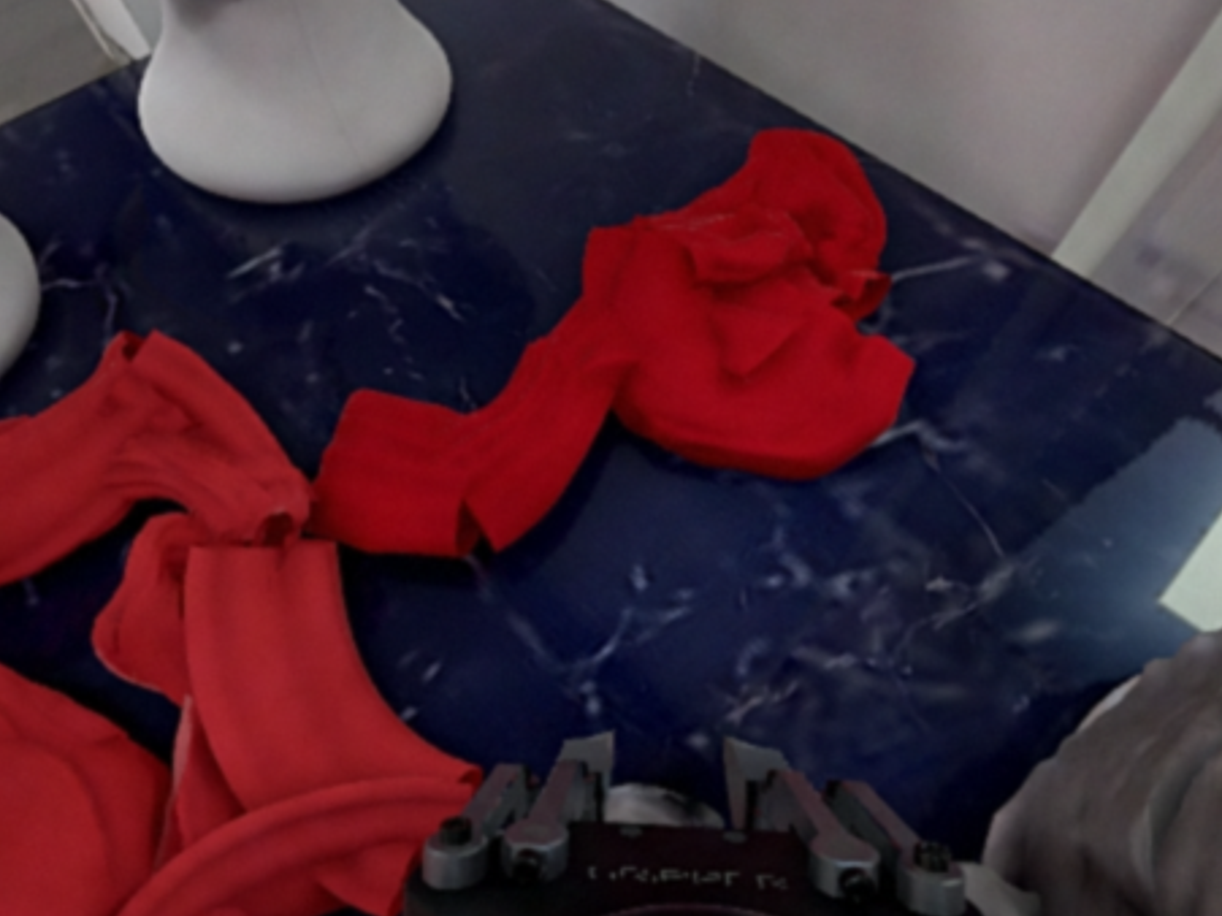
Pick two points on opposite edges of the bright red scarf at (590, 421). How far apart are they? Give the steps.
Real size ≈ 25.1 cm
Edges: (368, 551), (880, 252)
Size in the image = √((880 − 368)² + (551 − 252)²) = 593 px
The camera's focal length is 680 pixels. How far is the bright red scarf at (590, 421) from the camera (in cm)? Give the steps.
Distance from the camera = focal length × real size / size in the image = 680 × 25.1 / 593 = 28.8 cm
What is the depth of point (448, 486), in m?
0.244
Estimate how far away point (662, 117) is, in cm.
37.3
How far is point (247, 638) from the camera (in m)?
0.215
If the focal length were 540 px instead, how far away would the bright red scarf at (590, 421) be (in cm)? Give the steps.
Distance from the camera = focal length × real size / size in the image = 540 × 25.1 / 593 = 22.9 cm
